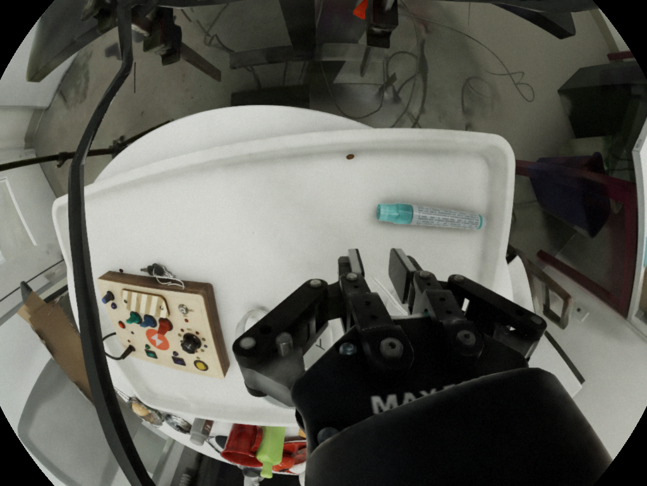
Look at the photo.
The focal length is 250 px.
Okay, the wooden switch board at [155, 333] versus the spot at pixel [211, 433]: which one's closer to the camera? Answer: wooden switch board at [155, 333]
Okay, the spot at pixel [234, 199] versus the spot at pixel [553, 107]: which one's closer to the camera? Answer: spot at pixel [234, 199]
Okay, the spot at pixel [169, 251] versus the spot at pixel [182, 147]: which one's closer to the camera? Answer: spot at pixel [182, 147]
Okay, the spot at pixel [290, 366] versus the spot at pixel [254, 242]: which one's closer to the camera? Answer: spot at pixel [290, 366]
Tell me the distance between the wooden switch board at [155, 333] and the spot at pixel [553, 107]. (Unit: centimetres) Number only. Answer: 178.8
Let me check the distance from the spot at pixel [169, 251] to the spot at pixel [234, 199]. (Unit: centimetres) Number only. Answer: 11.6
